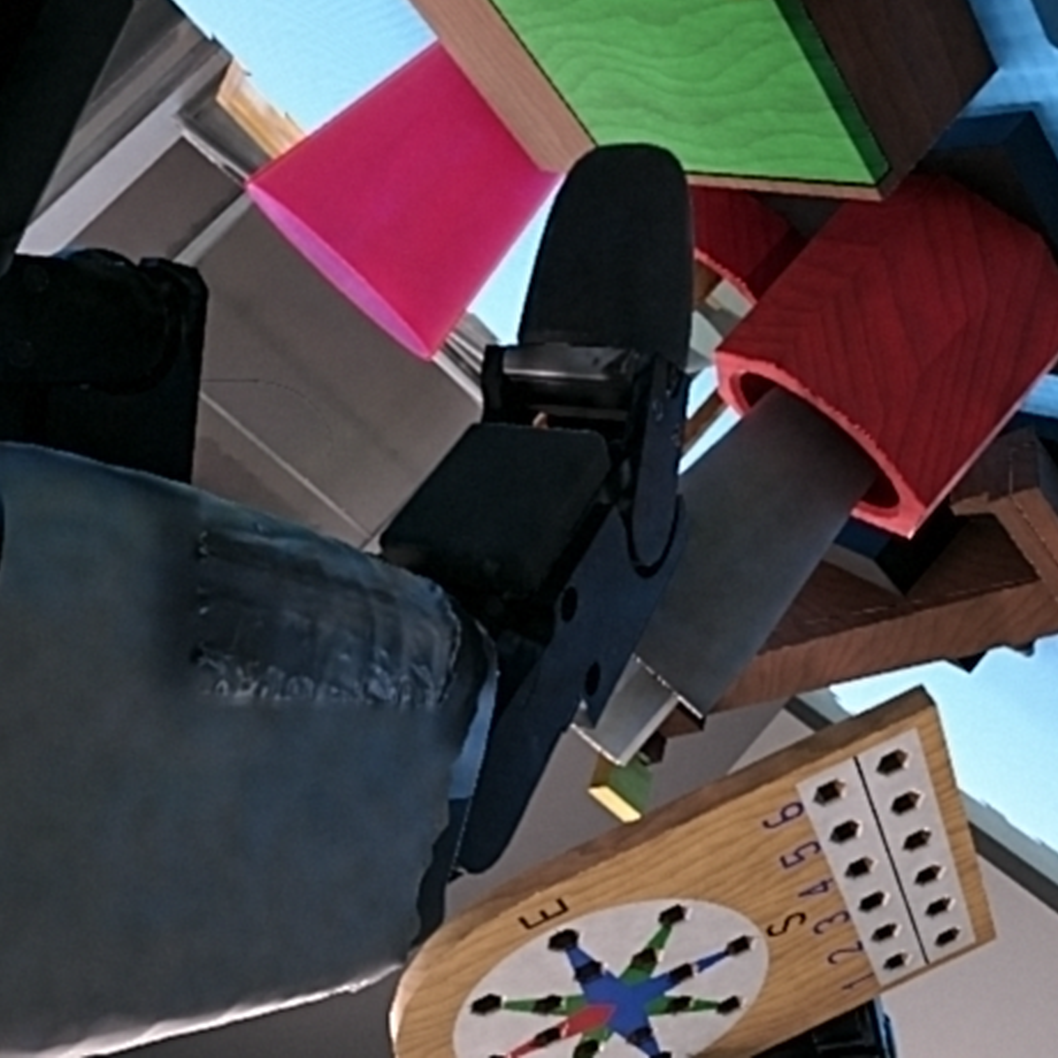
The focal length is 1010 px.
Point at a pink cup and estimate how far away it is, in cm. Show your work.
Position in the image: (456, 194)
Endpoints: (339, 113), (491, 274)
Apparent size = sqrt((491 - 339)**2 + (274 - 113)**2) = 221 px
Real size ~ 6.1 cm
Distance from the camera = focal length * real size / apparent size = 1010 * 6.1 / 221 = 27.9 cm
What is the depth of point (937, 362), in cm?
18.2
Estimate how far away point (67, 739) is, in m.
0.061
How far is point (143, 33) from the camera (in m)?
1.406
